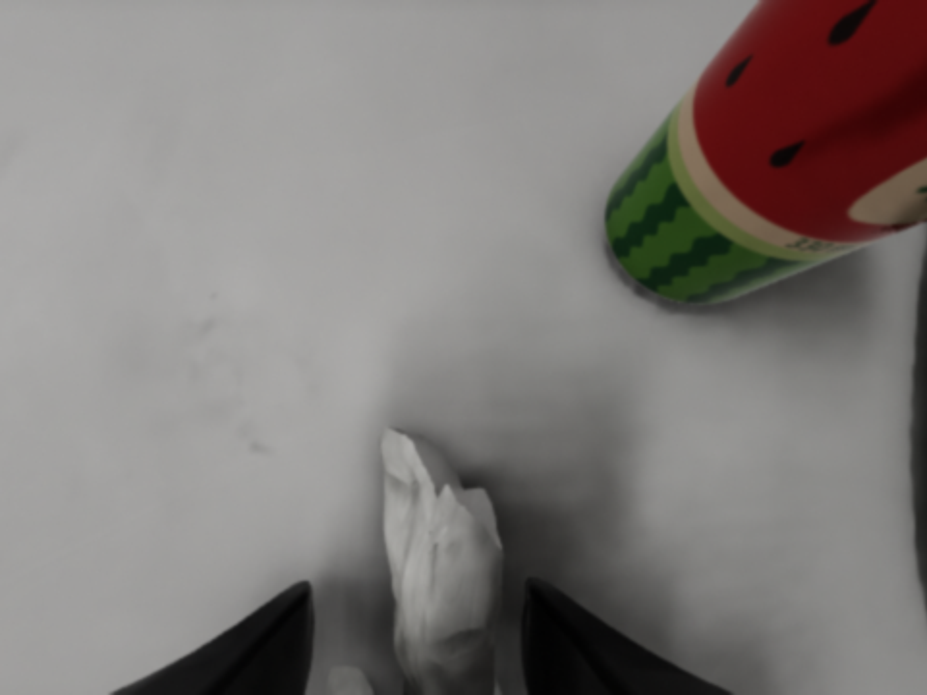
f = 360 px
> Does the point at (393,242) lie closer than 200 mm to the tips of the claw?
Yes
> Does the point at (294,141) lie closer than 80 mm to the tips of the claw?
No
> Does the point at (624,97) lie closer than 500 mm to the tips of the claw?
Yes
